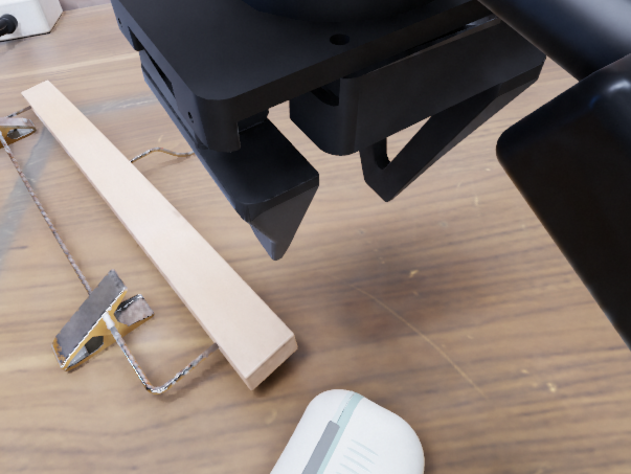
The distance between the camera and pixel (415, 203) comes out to 30.1 centimetres.
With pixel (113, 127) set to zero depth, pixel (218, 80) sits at -29.2 centimetres.
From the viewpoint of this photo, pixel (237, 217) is 30.0 centimetres away.
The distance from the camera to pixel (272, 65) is 8.6 centimetres.
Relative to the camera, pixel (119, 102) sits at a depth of 40.3 centimetres.
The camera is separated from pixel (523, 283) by 26.2 centimetres.
